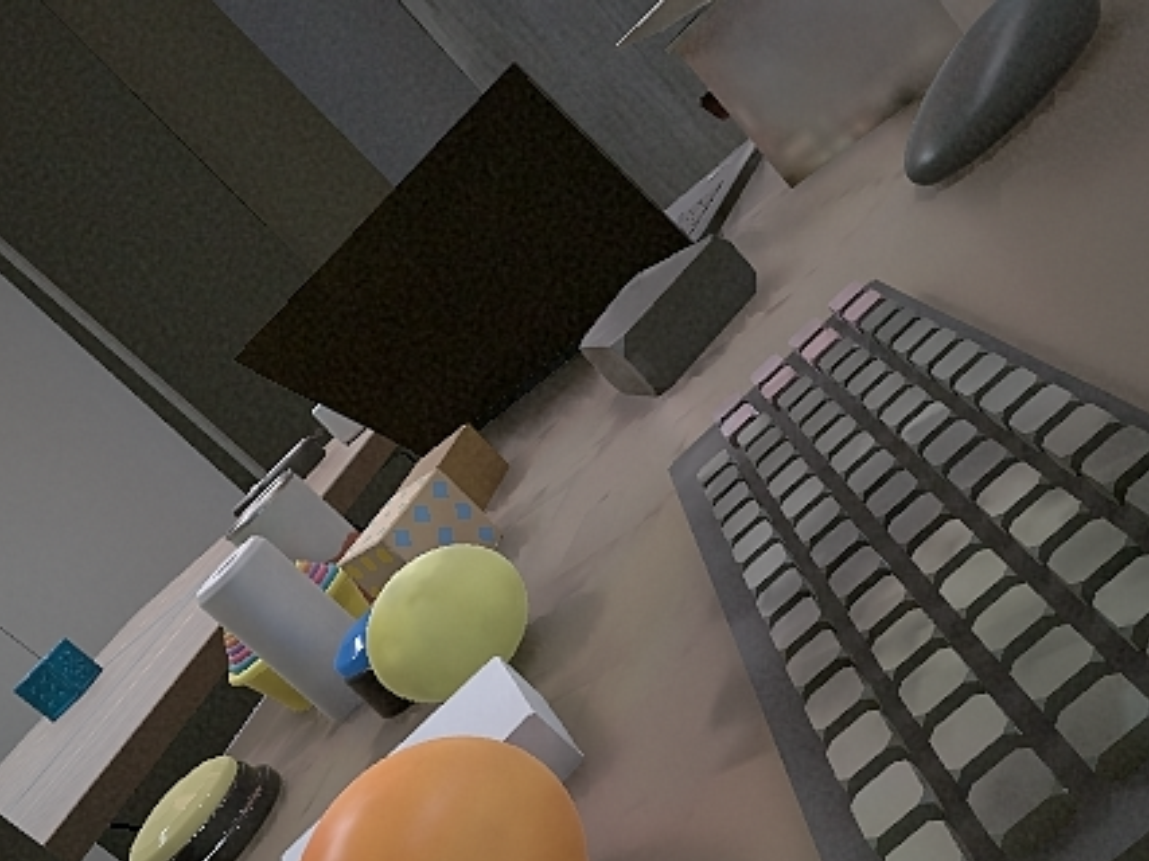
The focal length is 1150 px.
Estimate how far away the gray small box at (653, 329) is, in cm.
64.6
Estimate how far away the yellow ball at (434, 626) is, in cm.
45.6
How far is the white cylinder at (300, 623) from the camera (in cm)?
56.2
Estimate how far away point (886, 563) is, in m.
0.273
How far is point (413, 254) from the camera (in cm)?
74.6
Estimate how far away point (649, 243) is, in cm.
77.8
